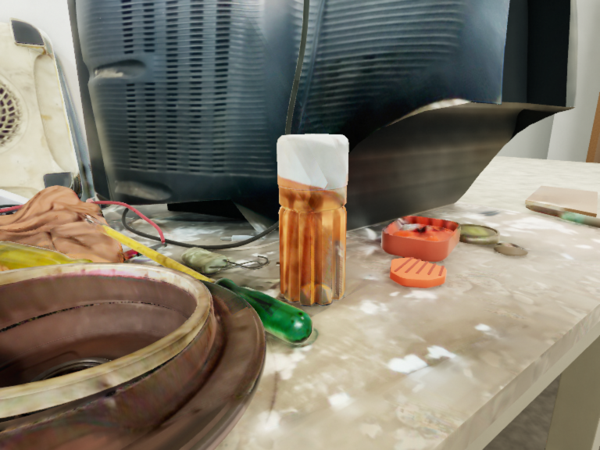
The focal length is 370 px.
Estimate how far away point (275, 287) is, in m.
0.331
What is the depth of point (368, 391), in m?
0.204
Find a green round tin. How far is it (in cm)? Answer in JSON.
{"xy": [471, 233], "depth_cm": 45.3}
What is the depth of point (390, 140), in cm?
38.3
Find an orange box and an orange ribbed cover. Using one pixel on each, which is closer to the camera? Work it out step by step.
Orange box: pixel (393, 241), depth ≈ 39.9 cm
Orange ribbed cover: pixel (422, 270), depth ≈ 34.0 cm
Comparison: 34.0 < 39.9
Answer: orange ribbed cover
